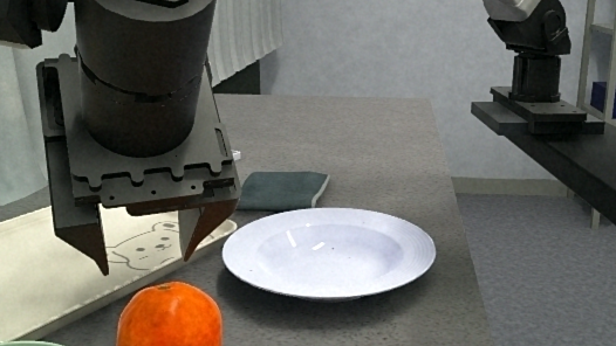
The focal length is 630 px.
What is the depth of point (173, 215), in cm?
83.2
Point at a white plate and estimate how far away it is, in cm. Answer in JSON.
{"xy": [374, 243], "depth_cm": 72.5}
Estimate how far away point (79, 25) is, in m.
0.261
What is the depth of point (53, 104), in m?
0.343
